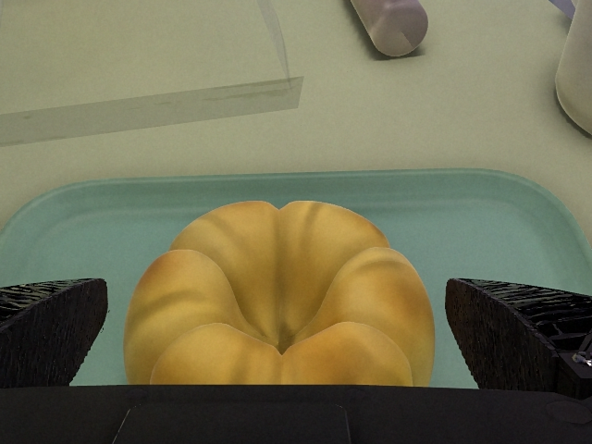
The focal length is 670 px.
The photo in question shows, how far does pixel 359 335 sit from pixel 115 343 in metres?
0.10

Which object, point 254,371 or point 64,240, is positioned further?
point 64,240

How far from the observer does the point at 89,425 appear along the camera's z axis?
6.6 centimetres

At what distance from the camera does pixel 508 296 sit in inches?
5.90

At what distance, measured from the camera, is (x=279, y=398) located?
0.07m

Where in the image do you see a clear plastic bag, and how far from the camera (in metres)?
[263,99], 0.311 metres

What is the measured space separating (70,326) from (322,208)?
7.9 cm

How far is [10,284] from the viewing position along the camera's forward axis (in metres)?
0.24

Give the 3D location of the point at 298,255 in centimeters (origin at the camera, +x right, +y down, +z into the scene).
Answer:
(0.1, 1.0, 19.6)

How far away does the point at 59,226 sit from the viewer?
0.870ft

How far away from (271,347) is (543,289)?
0.07m

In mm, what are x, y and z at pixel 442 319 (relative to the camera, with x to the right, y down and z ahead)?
(52, 34, 235)

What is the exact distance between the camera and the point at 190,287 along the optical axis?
7.01 inches

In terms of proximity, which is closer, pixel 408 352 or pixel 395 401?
pixel 395 401

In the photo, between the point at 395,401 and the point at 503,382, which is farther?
the point at 503,382

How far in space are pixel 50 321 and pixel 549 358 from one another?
4.05 inches

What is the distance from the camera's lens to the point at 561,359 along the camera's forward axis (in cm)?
11.5

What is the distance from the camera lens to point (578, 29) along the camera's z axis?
0.30 metres
